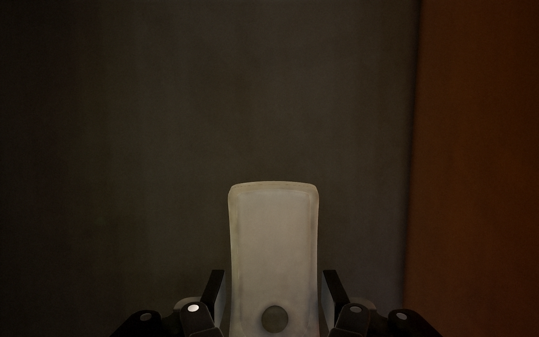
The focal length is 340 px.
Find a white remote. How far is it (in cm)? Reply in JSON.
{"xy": [290, 284], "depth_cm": 16.7}
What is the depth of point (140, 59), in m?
0.268
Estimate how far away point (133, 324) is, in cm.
13.5
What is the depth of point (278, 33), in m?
0.268
